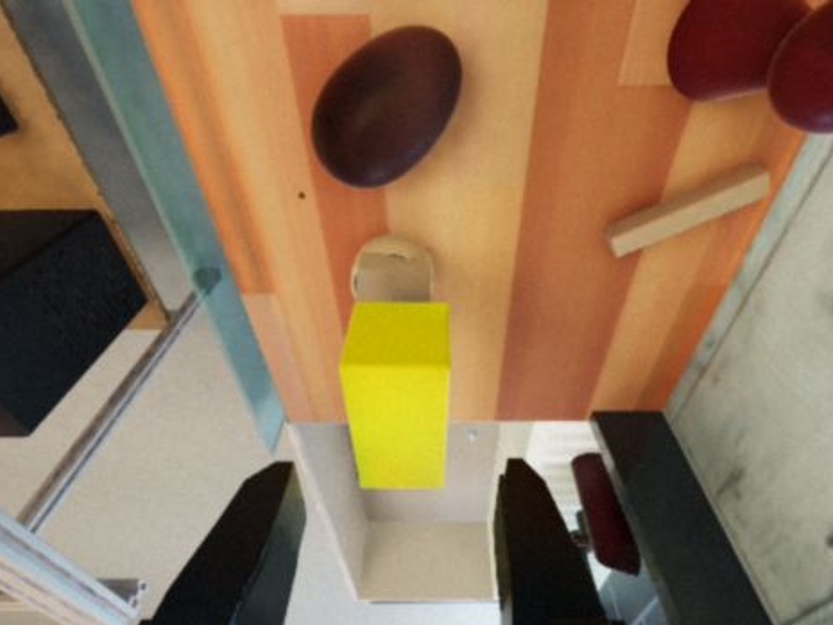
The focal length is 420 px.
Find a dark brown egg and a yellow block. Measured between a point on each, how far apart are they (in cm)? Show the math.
Dark brown egg: at (362, 113), depth ≈ 12.6 cm
Yellow block: at (396, 351), depth ≈ 11.0 cm
Offset in the image plane ≈ 7.1 cm
Depth offset = 12.6 − 11.0 = 1.6 cm
Distance = √(offset in the image plane² + depth offset²) = √(7.1² + 1.6²) = 7.3 cm
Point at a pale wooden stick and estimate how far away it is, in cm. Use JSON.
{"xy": [663, 222], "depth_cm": 17.8}
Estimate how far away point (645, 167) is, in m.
0.175
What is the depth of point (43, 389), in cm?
49.1
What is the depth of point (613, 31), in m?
0.145
